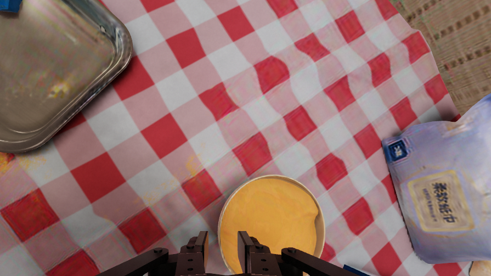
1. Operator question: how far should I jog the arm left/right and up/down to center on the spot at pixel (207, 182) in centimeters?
Left: 1.9 cm, then up: 4.9 cm
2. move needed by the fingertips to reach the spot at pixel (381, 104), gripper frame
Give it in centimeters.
Right: 25.8 cm, then up: 17.2 cm, then forward: 14.2 cm
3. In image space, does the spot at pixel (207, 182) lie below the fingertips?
No
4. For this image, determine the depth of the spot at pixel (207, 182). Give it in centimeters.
~24.8 cm
